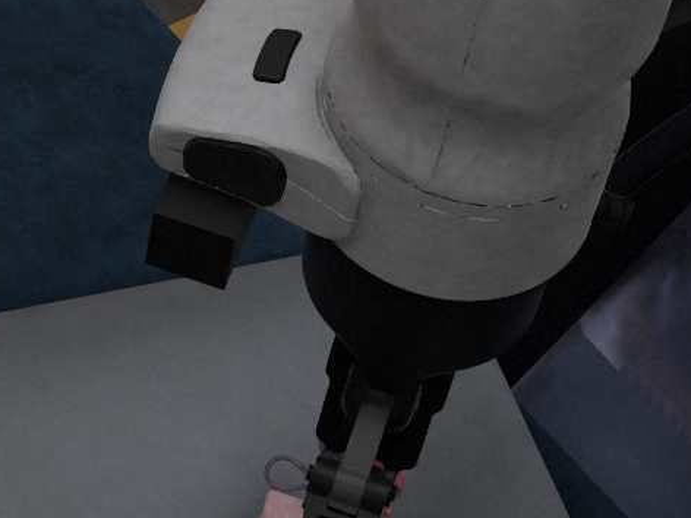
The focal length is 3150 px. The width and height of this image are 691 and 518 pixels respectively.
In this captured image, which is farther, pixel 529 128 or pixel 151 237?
pixel 151 237

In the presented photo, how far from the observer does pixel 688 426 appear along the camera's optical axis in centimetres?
139.9

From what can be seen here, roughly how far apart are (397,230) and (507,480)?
0.29 m

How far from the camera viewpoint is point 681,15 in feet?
4.30

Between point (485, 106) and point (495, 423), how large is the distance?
0.35m

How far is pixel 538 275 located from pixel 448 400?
272 mm

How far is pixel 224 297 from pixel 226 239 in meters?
0.28

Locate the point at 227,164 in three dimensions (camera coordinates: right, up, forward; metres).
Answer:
(-0.034, 0.027, 0.908)

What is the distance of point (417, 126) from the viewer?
2.826 ft

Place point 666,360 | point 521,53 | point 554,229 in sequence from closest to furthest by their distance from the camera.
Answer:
point 521,53, point 554,229, point 666,360

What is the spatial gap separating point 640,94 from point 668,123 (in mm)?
41

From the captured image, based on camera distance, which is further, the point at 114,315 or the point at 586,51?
the point at 114,315

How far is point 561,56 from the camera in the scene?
32.47 inches

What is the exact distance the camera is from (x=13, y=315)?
1170 millimetres

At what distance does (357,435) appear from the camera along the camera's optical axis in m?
0.96

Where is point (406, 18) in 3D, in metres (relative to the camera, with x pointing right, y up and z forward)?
(0.016, 0.063, 0.831)

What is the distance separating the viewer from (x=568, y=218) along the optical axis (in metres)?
0.90

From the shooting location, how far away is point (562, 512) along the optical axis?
115.9 centimetres

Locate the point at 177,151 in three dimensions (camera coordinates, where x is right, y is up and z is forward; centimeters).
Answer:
(-4.8, 3.1, 91.1)

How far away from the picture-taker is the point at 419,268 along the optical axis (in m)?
0.90

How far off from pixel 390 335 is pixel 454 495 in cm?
22.6

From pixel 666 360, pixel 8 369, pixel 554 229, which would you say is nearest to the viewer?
pixel 554 229

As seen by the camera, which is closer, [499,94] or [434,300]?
[499,94]
